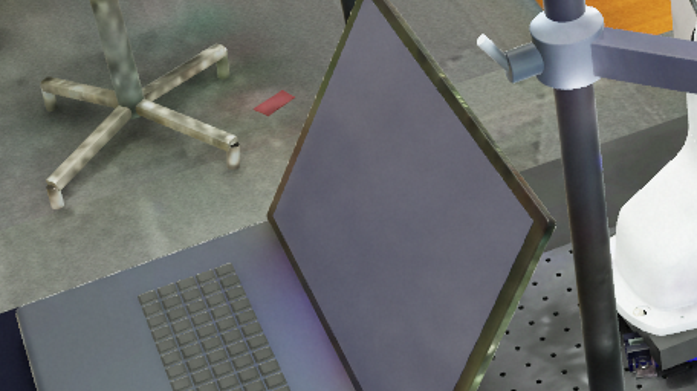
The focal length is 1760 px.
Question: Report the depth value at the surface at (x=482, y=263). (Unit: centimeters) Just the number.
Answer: 130

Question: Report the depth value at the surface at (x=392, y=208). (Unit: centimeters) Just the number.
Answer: 144

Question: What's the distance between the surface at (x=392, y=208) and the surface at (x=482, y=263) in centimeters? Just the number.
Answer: 16

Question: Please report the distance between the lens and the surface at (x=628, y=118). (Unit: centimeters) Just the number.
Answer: 319

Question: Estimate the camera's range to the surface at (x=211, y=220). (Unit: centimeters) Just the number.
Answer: 319

